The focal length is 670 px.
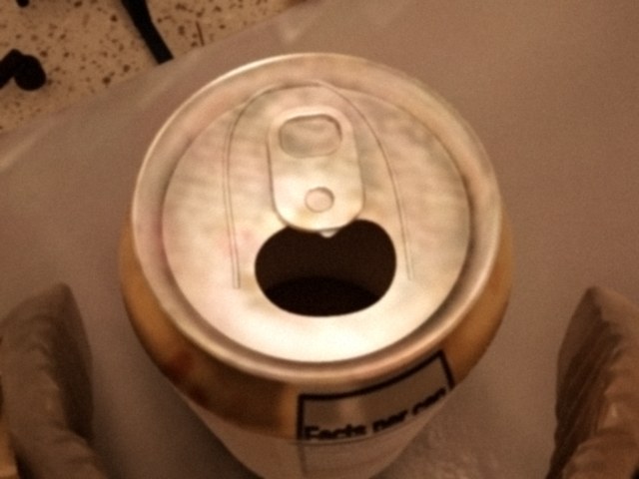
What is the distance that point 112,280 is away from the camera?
22.5 cm

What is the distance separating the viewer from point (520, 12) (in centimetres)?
27.4

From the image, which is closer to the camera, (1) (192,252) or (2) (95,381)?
(1) (192,252)

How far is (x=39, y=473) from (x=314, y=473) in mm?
60

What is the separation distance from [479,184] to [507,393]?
12.5 centimetres

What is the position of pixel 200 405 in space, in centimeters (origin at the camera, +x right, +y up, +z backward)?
(-1.8, -2.5, -10.1)

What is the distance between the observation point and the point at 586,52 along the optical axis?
10.47 inches

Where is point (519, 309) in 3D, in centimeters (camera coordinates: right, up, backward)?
(6.6, -2.3, -22.1)

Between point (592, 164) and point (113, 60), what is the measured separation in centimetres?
122.7

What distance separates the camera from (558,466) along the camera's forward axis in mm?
132

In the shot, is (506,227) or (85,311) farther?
(85,311)

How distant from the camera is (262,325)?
3.78 inches

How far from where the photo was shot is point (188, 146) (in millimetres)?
110

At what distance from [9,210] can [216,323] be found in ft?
0.557

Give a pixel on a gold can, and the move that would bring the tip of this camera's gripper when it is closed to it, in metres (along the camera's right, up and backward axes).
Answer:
[346,297], offset (0.007, -0.006, -0.054)

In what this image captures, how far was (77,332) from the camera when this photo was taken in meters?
0.139

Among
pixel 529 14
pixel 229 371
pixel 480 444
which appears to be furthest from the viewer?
pixel 529 14

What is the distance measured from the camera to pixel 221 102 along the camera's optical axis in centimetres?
11.1
